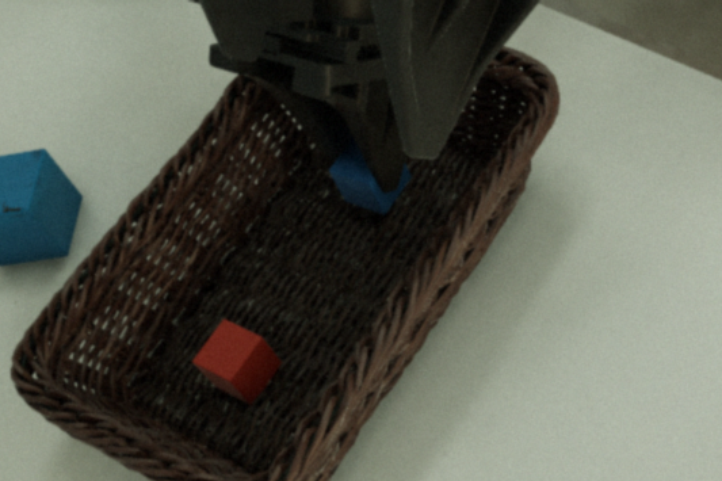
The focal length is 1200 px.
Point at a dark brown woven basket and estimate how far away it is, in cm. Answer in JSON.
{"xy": [172, 464], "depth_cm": 57.9}
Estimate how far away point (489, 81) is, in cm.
67.7
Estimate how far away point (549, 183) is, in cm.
69.3
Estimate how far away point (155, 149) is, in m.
0.799
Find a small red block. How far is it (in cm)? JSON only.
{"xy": [229, 370], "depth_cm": 62.3}
